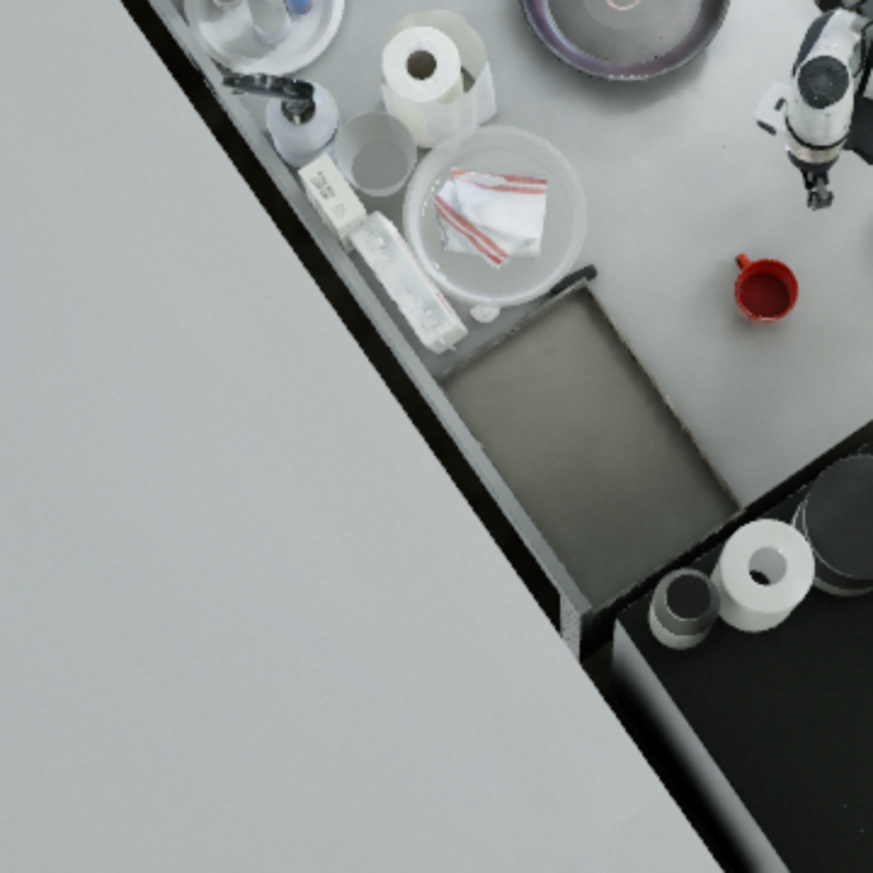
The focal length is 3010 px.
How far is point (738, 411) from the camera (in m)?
4.333
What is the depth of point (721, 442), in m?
4.326
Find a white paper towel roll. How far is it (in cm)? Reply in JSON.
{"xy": [437, 61], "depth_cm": 409.7}
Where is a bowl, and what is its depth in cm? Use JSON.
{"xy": [525, 277], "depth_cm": 432.6}
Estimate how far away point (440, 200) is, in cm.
426.4
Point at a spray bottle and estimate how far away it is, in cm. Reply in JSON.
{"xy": [306, 112], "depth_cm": 417.2}
